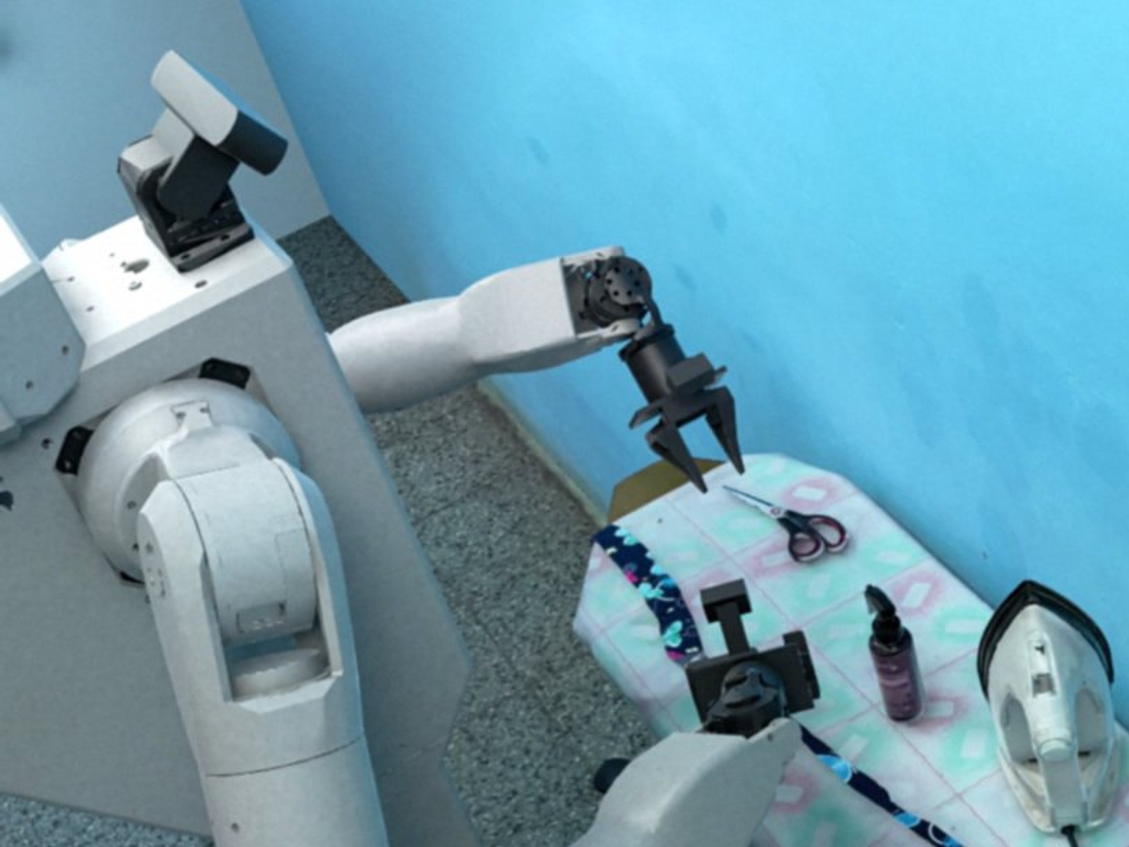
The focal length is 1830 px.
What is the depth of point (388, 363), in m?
1.888
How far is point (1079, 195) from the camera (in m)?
1.425
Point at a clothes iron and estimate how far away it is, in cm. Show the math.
Pixel: (1060, 764)
Opposite edges: (992, 717), (1110, 694)
Apparent size = √((1110 - 992)² + (717 - 694)²) = 120 px
Actual size ≈ 10.8 cm
Distance = focal length × actual size / apparent size = 1830 × 10.8 / 120 = 164.7 cm
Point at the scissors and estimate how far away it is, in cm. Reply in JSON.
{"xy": [797, 526], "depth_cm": 209.3}
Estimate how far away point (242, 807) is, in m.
1.221
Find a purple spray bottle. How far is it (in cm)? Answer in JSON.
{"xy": [890, 671], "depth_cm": 178.3}
